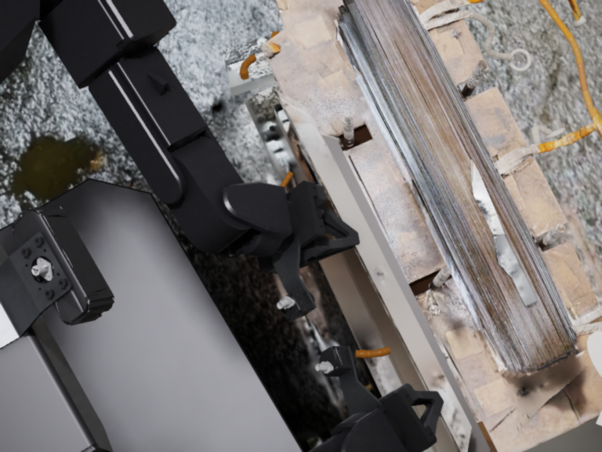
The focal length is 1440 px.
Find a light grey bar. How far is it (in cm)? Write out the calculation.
Position in the image: (429, 374)
Edge pixels: (292, 99), (468, 444)
Span in the image = sqrt((468 - 292)^2 + (444 - 99)^2) = 387 px
Actual span ≈ 43.1 cm
Depth = focal length * actual span / span in the image = 1440 * 43.1 / 387 = 160.4 cm
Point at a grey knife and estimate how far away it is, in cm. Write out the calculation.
Position in the image: (503, 256)
Edge pixels: (471, 180), (528, 305)
Span in the image = sqrt((528 - 471)^2 + (305 - 180)^2) = 137 px
Actual span ≈ 15.2 cm
Depth = focal length * actual span / span in the image = 1440 * 15.2 / 137 = 159.8 cm
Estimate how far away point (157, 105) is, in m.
1.456
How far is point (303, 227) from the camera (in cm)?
150.4
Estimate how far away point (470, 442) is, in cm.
162.0
